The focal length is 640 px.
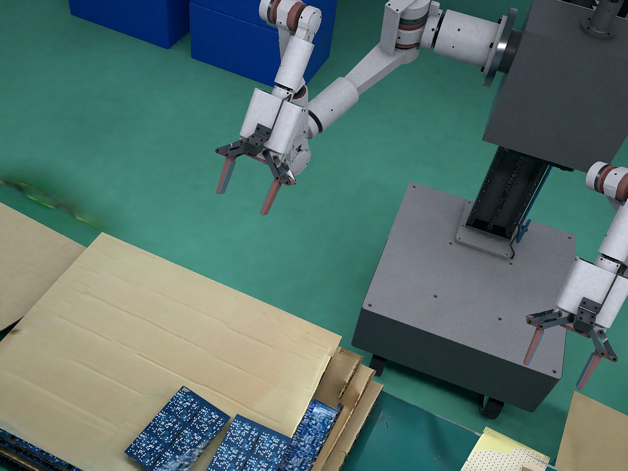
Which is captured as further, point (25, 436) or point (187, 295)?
point (187, 295)

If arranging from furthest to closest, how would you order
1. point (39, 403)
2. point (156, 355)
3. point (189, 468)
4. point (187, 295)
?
point (187, 295) → point (156, 355) → point (39, 403) → point (189, 468)

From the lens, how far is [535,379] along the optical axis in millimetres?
1710

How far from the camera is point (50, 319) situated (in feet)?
3.65

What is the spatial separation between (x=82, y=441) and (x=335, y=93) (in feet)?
2.68

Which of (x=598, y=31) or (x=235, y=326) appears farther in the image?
(x=598, y=31)

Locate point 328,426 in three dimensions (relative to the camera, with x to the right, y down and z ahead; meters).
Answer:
(0.024, 0.311, 1.041)

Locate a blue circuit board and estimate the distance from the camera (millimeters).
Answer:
(59, 463), 954 millimeters

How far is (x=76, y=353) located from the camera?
1073mm

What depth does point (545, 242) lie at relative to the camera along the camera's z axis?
2.00m

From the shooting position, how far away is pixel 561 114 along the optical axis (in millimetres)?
1320

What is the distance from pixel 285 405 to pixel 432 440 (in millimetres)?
290

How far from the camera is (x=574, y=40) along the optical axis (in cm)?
122.2

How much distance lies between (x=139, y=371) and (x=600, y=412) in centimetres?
126.1

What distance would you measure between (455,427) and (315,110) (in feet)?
2.23

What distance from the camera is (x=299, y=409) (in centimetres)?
105.2

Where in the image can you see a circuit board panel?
[232,440]

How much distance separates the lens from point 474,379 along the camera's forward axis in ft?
5.93

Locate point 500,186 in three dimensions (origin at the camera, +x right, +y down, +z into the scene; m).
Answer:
(0.539, -0.141, 1.849)
